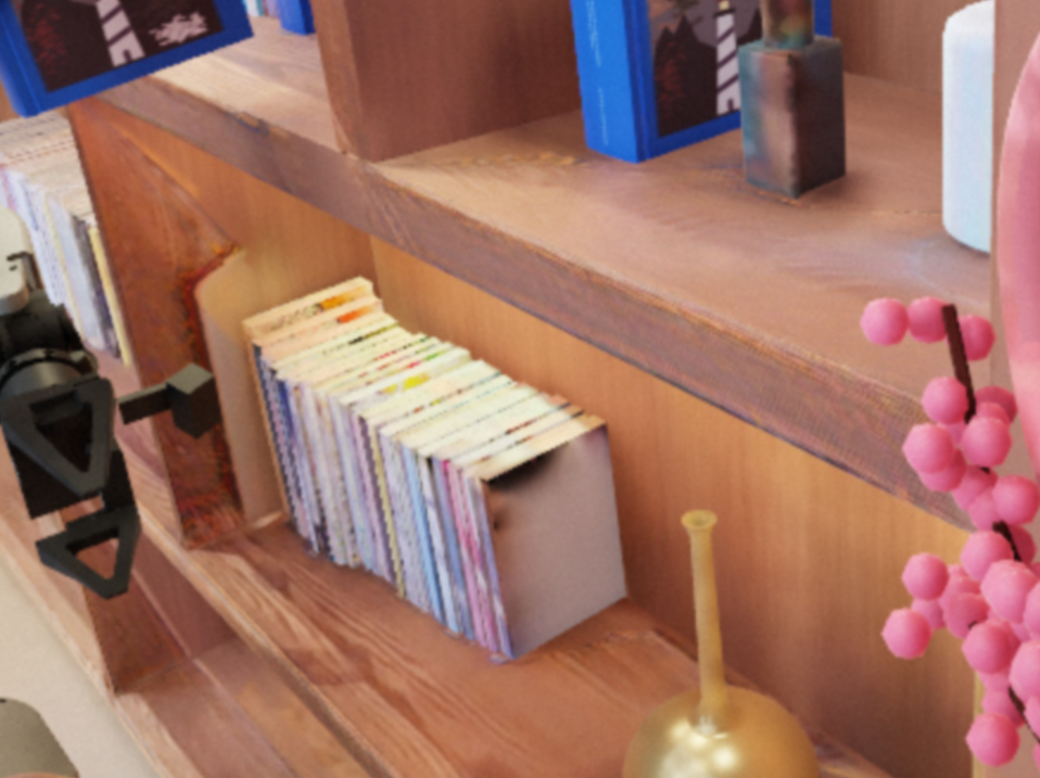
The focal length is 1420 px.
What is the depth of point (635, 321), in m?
0.671
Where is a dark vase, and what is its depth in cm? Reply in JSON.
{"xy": [794, 60], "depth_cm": 68.9}
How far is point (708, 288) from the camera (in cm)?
64.0
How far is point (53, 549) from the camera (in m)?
0.930
